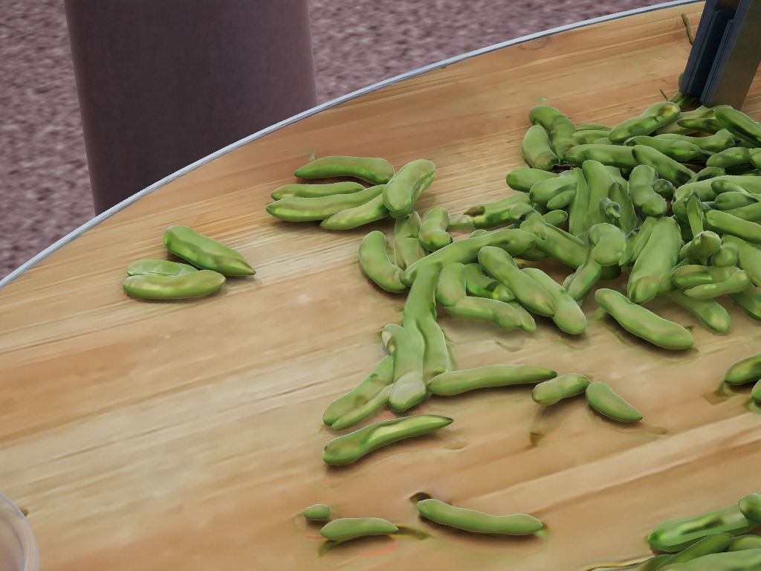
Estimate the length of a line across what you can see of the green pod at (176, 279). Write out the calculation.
True size ≈ 4.6 cm
Edges: (125, 279), (225, 279)
Size in pixels = 225 - 125 = 100 px
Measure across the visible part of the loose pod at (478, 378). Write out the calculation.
True size ≈ 5.1 cm
Edges: (425, 386), (546, 368)
Size in pixels = sqrt((546 - 425)^2 + (386 - 368)^2) = 122 px
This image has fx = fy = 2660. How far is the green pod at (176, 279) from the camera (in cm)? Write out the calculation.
Depth = focal length * true size / size in pixels = 2660 * 4.6 / 100 = 122.4 cm
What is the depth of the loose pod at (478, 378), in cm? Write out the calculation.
Depth = focal length * true size / size in pixels = 2660 * 5.1 / 122 = 111.2 cm
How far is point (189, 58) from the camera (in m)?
1.863
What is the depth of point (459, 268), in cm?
117.4
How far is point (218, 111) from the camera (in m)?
1.890
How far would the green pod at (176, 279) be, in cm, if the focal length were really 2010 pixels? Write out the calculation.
Depth = focal length * true size / size in pixels = 2010 * 4.6 / 100 = 92.5 cm
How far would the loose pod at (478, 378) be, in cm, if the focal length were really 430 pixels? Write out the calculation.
Depth = focal length * true size / size in pixels = 430 * 5.1 / 122 = 18.0 cm
